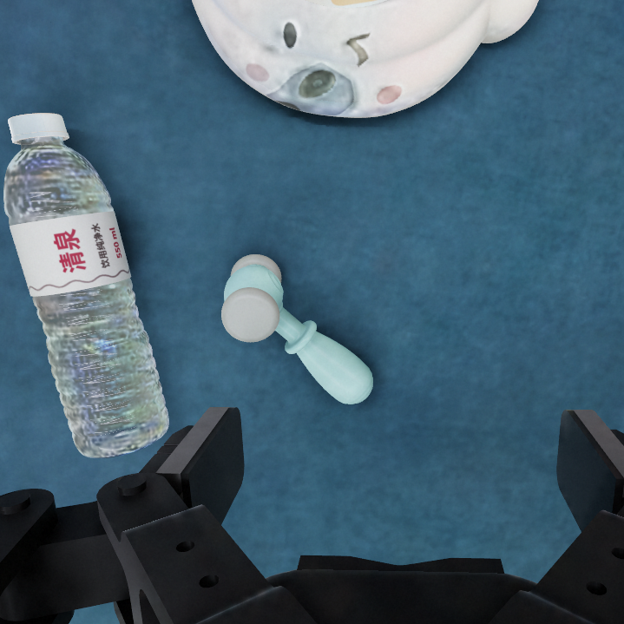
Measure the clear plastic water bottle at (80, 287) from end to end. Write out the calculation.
True size ≈ 20.4 cm
Edges: (38, 137), (128, 453)
Apparent size = sqrt((128 - 38)^2 + (453 - 137)^2) = 329 px
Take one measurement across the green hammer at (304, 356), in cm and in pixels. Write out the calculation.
True size ≈ 11.7 cm
Edges: (230, 274), (346, 403)
Apparent size = sqrt((346 - 230)^2 + (403 - 274)^2) = 173 px
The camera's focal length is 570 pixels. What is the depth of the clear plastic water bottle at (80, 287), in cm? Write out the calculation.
Distance = focal length * true size / apparent size = 570 * 20.4 / 329 = 35.3 cm
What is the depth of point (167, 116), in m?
0.380
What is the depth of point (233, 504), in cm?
45.4
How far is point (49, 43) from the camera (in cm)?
37.1
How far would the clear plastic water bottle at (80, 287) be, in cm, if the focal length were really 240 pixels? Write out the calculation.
Distance = focal length * true size / apparent size = 240 * 20.4 / 329 = 14.9 cm
